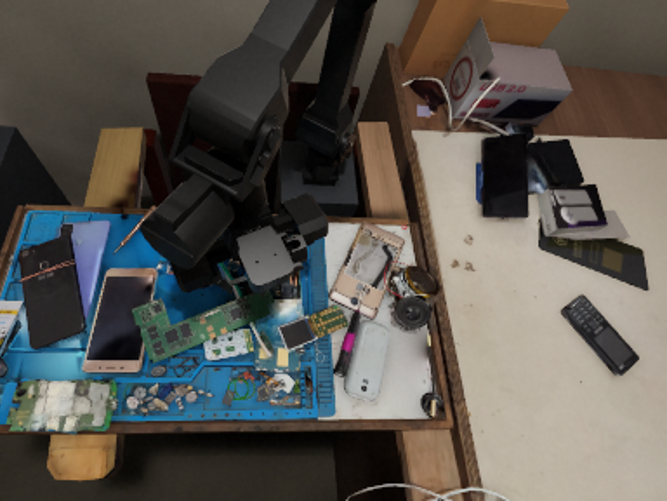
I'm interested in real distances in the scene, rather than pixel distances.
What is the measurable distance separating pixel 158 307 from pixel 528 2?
0.81 m

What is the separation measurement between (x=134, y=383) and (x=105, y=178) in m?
0.37

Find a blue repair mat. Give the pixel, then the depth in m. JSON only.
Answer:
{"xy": [47, 223], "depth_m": 0.598}

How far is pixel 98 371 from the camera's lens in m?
0.51

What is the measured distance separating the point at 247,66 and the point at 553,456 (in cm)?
64.1

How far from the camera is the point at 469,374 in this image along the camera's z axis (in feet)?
2.03

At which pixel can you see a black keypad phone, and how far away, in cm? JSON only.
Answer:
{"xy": [608, 352], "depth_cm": 67.4}

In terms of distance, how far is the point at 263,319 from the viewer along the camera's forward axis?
1.914 feet

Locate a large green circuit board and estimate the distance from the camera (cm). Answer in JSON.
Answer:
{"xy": [226, 320], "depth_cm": 56.2}

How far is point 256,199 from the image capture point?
39.1 cm

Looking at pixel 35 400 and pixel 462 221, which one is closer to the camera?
pixel 35 400

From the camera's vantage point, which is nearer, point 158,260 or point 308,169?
point 158,260

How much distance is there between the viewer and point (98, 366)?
50.8 centimetres

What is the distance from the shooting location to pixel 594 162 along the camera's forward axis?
34.05 inches

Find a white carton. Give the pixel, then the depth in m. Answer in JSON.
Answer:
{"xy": [542, 79], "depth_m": 0.792}

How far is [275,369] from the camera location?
1.823 ft

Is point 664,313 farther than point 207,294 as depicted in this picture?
Yes

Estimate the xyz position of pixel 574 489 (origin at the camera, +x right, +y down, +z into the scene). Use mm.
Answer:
(326, 328, 585)

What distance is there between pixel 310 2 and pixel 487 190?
53.0 cm

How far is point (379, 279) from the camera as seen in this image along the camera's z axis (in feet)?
2.17

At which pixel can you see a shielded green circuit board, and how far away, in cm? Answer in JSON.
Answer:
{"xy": [66, 402], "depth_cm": 48.0}

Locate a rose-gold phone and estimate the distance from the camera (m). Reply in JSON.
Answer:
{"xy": [125, 291], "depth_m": 0.561}

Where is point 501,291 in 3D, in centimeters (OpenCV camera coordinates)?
(27.2, 6.7, 69.1)
